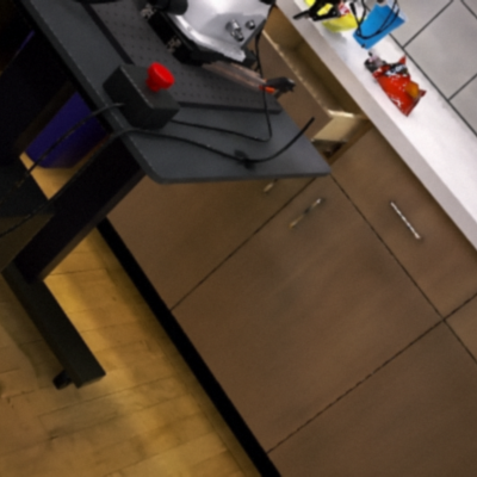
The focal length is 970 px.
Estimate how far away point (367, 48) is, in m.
2.415
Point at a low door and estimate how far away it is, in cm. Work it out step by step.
Position in the image: (291, 339)
Edges: (245, 243), (355, 386)
Size in the image = √((355 - 245)² + (386 - 243)²) = 180 px
Physical size ≈ 43.0 cm
Depth = focal length · physical size / size in the image = 970 · 43.0 / 180 = 231.7 cm
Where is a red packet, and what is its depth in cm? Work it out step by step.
Position in the image: (408, 95)
Edges: (387, 63), (416, 104)
Size in the image = √((416 - 387)² + (104 - 63)²) = 50 px
Physical size ≈ 11.9 cm
Depth = focal length · physical size / size in the image = 970 · 11.9 / 50 = 230.9 cm
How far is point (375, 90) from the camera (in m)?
2.197
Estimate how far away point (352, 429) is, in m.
2.242
